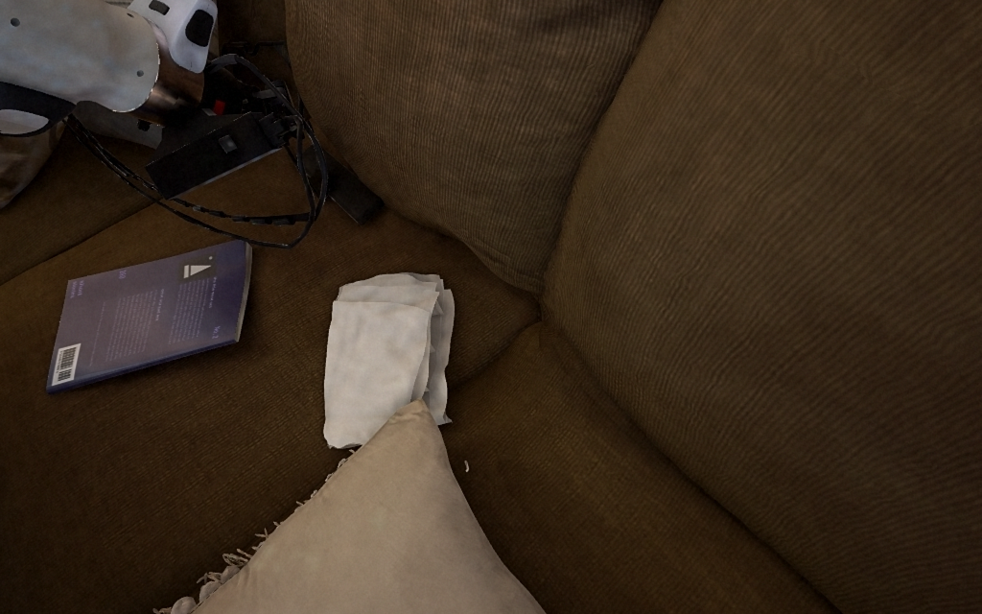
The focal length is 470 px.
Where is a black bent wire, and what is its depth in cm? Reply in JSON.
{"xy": [227, 50], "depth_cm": 81.8}
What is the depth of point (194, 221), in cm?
53.8
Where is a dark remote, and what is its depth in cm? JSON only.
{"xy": [350, 187], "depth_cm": 66.0}
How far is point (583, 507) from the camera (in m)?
0.435
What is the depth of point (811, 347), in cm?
25.0
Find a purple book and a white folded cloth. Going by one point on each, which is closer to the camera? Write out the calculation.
Purple book: at (200, 288), depth ≈ 58.6 cm
White folded cloth: at (375, 336), depth ≈ 51.9 cm
Depths: 51.9 < 58.6
Closer: white folded cloth
